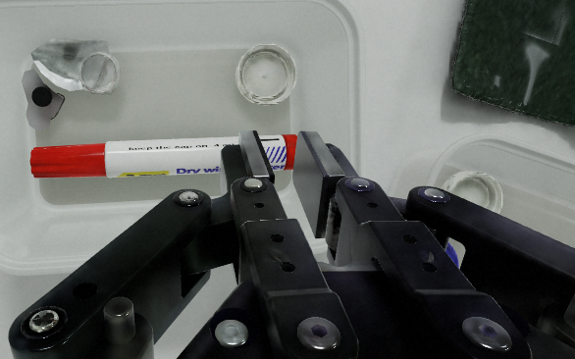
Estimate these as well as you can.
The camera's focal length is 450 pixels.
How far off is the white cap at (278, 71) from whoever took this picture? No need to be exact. around 24 cm
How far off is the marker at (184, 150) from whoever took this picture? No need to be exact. around 22 cm
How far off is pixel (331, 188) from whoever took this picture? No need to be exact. around 14 cm
